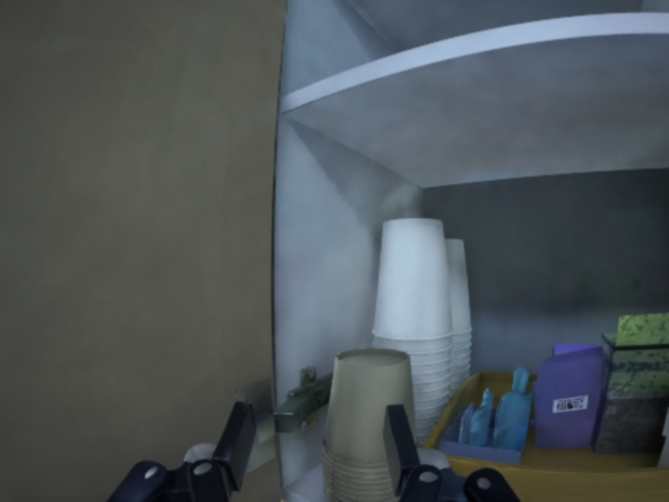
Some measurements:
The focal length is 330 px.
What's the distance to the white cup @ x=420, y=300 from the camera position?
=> 27.0 cm
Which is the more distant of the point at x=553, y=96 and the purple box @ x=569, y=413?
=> the purple box @ x=569, y=413
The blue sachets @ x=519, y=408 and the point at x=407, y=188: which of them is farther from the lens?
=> the point at x=407, y=188
